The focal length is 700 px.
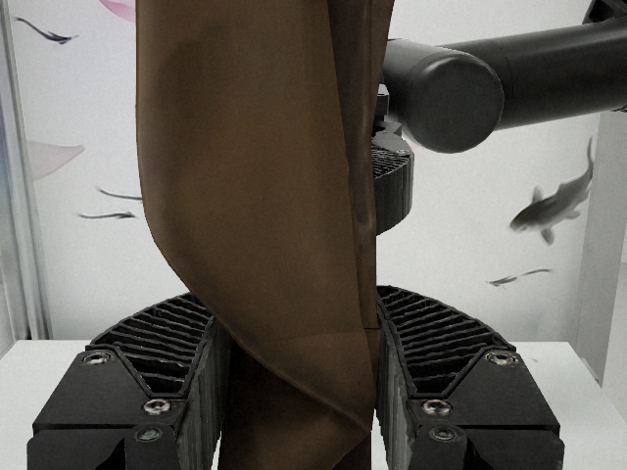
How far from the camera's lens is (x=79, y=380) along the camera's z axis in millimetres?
131

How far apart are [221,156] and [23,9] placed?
744 mm

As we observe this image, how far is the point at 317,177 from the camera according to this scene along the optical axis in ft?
0.46

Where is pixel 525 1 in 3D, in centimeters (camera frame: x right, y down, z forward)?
(23.3, -25.7, 76.6)

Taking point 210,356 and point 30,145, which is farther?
point 30,145

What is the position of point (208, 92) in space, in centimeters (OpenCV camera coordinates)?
(-2.1, -2.9, 14.1)

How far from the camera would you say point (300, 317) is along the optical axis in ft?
0.45

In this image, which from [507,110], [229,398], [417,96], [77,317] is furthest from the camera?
[77,317]

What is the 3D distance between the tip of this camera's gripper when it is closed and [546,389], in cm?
63.8

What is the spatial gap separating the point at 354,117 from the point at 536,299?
29.93 inches

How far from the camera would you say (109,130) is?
0.82m

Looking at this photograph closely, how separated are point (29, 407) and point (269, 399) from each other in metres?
0.65

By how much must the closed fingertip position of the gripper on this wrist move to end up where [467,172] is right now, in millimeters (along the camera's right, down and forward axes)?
(186, -99, 641)

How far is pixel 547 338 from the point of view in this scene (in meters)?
0.90

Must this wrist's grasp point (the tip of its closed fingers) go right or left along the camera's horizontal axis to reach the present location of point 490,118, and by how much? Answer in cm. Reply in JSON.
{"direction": "right", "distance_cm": 13.4}

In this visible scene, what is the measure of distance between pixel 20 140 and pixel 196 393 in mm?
754

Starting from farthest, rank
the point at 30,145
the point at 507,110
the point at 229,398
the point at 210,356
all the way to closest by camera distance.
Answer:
1. the point at 30,145
2. the point at 507,110
3. the point at 229,398
4. the point at 210,356

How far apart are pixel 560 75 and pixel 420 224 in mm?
329

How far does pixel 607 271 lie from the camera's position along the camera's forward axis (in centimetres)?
84.9

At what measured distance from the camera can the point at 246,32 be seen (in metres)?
0.14

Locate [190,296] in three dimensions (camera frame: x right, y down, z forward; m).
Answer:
(-0.031, 0.015, 0.175)

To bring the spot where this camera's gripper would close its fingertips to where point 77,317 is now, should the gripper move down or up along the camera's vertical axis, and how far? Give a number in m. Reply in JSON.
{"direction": "down", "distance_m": 0.081}

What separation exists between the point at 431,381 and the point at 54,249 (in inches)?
31.92

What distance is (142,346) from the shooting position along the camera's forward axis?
0.486 ft

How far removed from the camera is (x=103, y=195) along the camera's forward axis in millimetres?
844

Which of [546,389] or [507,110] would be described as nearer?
[507,110]

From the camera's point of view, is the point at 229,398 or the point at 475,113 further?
the point at 475,113
